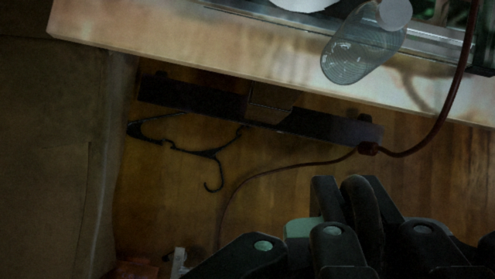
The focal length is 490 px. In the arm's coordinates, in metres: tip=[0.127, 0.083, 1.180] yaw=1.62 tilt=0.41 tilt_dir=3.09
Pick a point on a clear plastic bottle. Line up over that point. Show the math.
Clear plastic bottle: at (363, 33)
Where the gripper would land: (241, 180)
Offset right in the picture ≈ 0.088 m
Offset up in the picture ≈ 0.142 m
Picture right, in the arm's axes = (cos(yaw), sin(yaw)) = (cos(1.62), sin(1.62)) = (-0.049, 0.999)
Picture up, in the arm's axes = (-sin(yaw), cos(yaw)) = (-0.999, -0.049)
Move = offset right * picture right + offset up * picture up = 0.088 * (-0.049, 0.999) + 0.142 * (-0.999, -0.049) = (-0.146, 0.081) m
Target = tip + move = (0.127, 0.083) + (-0.146, 0.081) = (-0.019, 0.164) m
Length of the move = sqrt((-0.146)^2 + 0.081^2) = 0.167 m
Lined up before moving (within 0.02 m)? 0.167 >= 0.02, so no
